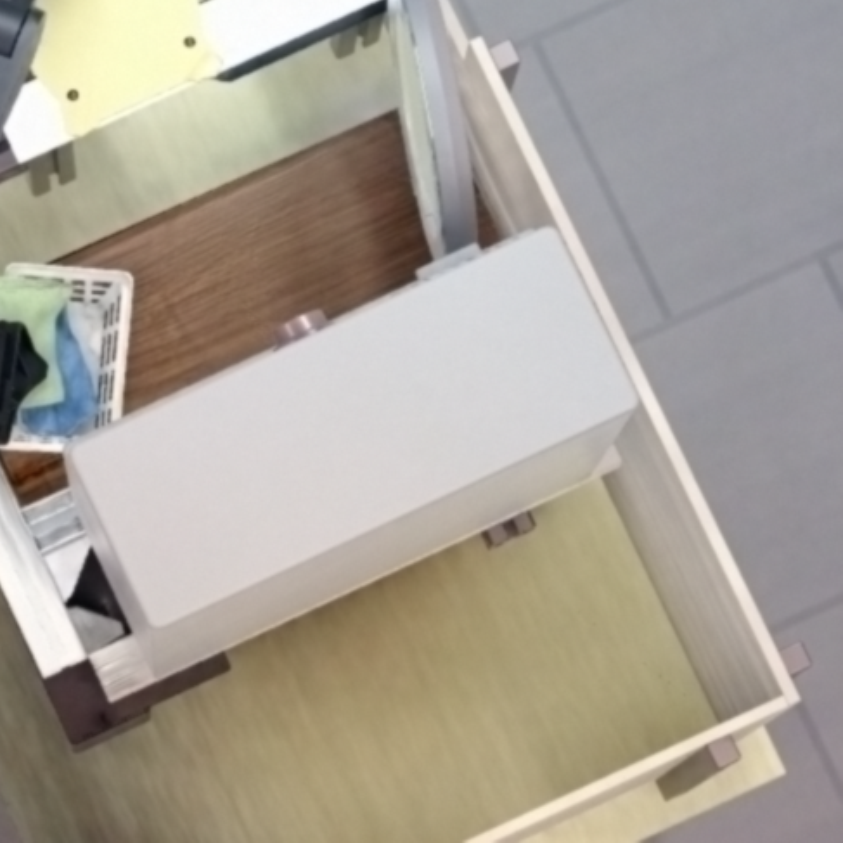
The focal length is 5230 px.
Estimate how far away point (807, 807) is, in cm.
491.7
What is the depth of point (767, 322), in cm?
499.0
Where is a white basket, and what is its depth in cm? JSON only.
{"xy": [83, 321], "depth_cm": 413.7}
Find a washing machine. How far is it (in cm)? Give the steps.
Position in the image: (509, 400)
Edges: (100, 565), (607, 330)
Apparent size = √((607 - 100)² + (565 - 330)²) = 559 px
True size ≈ 38.9 cm
Depth = focal length × true size / apparent size = 5230 × 38.9 / 559 = 363.9 cm
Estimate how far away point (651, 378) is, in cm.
498.6
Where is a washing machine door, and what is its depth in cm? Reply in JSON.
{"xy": [440, 184], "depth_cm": 382.3}
